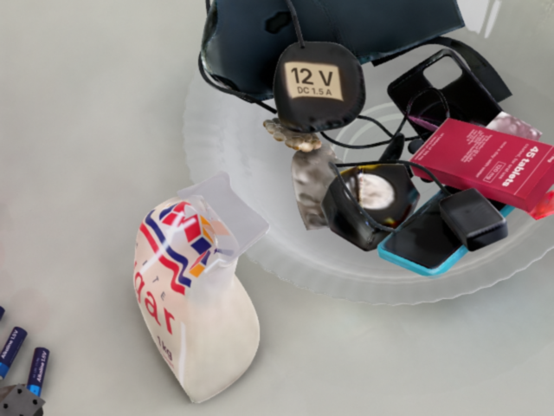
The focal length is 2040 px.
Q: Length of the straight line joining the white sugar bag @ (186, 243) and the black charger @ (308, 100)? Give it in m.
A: around 0.21 m
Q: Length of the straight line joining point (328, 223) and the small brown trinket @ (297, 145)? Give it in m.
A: around 0.08 m
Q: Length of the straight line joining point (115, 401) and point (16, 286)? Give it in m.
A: around 0.16 m
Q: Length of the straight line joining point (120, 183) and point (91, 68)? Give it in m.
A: around 0.14 m
